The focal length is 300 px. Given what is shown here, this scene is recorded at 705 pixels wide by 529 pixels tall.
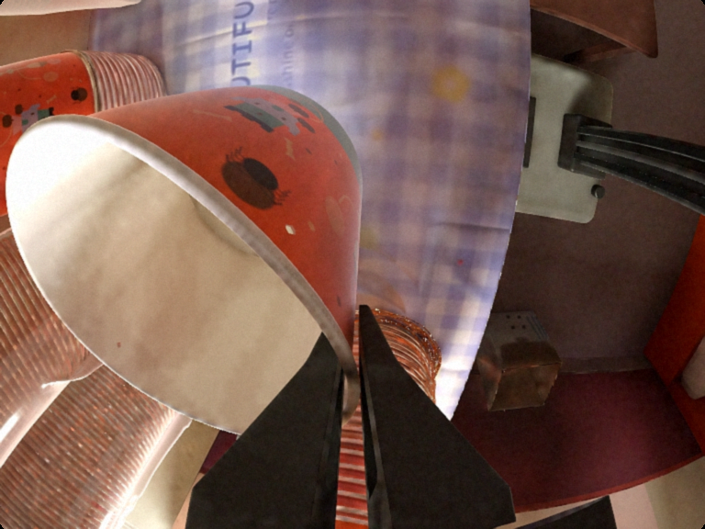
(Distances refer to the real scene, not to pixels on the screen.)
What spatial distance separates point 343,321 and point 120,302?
15.5cm

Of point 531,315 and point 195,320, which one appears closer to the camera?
point 195,320

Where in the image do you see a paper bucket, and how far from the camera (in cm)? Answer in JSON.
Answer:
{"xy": [227, 201], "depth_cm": 4.7}

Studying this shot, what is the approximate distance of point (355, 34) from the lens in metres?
0.223

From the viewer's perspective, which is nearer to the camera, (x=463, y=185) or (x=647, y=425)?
(x=463, y=185)

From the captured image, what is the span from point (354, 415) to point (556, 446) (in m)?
1.109

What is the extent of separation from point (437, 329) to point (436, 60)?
0.295m

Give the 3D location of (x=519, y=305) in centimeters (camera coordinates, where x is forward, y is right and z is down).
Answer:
(111.4, 69.1, 17.0)

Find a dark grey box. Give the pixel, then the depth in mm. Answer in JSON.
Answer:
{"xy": [517, 333], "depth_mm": 1006}

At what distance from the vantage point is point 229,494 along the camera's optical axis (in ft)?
0.108

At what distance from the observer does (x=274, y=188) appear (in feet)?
0.222

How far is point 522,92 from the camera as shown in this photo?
22.1 centimetres

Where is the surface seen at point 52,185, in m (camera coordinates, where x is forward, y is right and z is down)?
(0.080, -0.128, -0.033)

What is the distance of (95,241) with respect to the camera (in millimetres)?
127

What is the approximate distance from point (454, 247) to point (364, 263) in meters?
0.098

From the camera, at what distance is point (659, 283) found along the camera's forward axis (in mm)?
932

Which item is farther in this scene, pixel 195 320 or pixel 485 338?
pixel 485 338

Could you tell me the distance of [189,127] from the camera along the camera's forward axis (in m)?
0.059

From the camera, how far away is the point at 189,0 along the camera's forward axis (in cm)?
21.3
